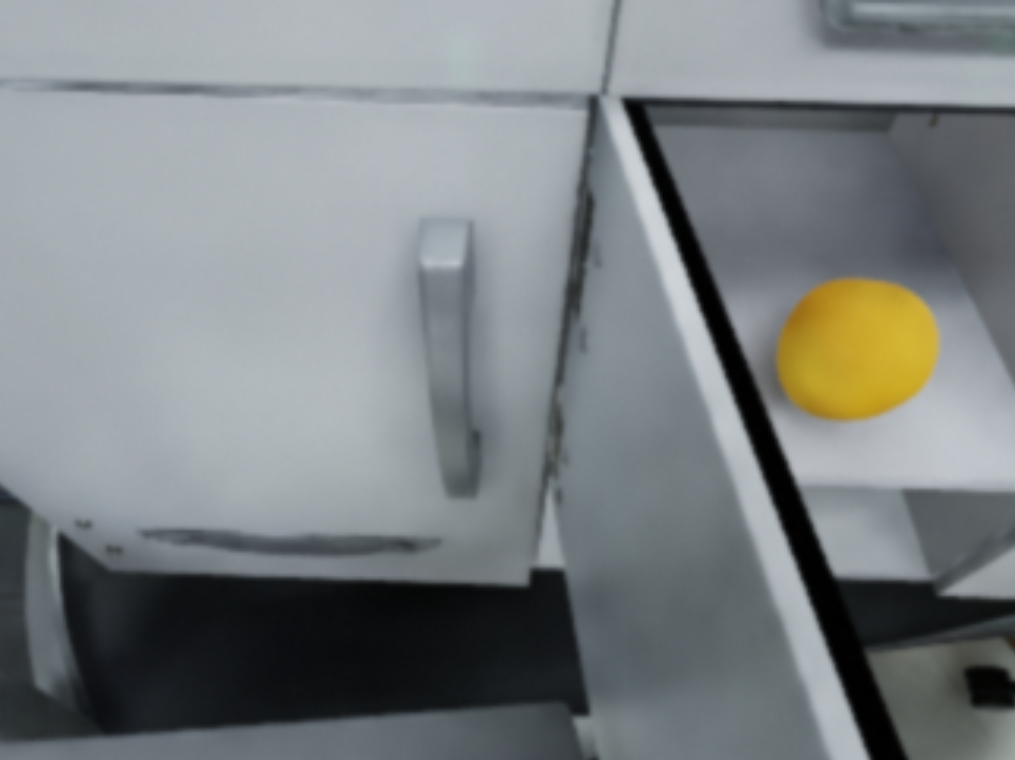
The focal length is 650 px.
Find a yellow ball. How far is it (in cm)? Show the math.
Location: (855, 376)
Edge pixels: (857, 281), (857, 419)
Size in the image = 419 - 281 = 138 px
True size ≈ 6.0 cm
Depth = focal length × true size / size in the image = 650 × 6.0 / 138 = 28.3 cm
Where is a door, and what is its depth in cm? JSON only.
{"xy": [783, 745], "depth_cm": 8.8}
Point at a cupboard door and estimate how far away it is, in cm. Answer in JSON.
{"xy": [335, 351], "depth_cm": 21.8}
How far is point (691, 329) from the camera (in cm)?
11.2
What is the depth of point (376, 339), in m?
0.212
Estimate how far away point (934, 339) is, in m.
0.277
